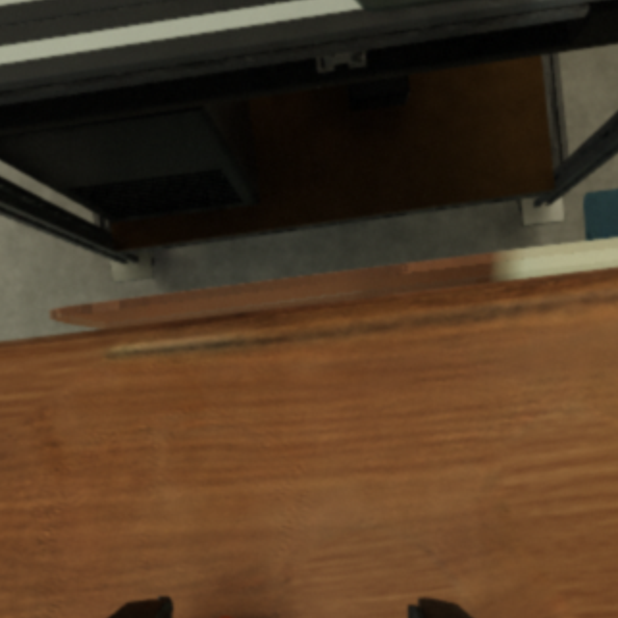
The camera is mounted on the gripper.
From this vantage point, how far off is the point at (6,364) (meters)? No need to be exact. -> 0.28 m
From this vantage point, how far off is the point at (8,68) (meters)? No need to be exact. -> 0.28 m
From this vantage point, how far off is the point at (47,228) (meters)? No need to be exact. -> 0.67 m
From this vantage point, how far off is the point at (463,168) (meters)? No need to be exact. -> 0.78 m
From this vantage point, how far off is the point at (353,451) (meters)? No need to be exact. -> 0.27 m
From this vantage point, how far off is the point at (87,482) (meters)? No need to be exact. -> 0.27 m
